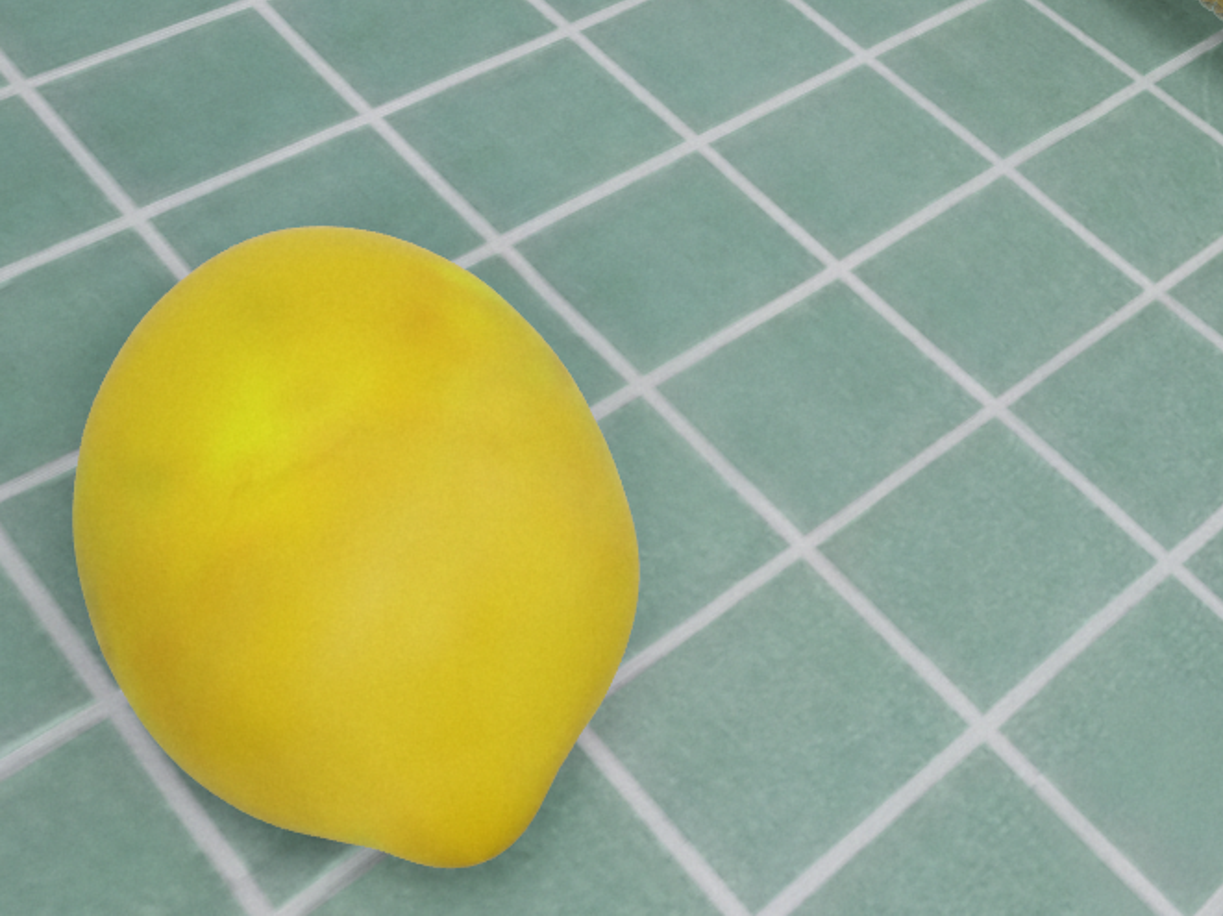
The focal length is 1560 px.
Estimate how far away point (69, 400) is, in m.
0.24
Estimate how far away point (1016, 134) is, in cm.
31.2
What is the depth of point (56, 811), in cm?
19.9
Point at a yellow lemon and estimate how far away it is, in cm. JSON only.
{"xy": [378, 426], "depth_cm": 16.7}
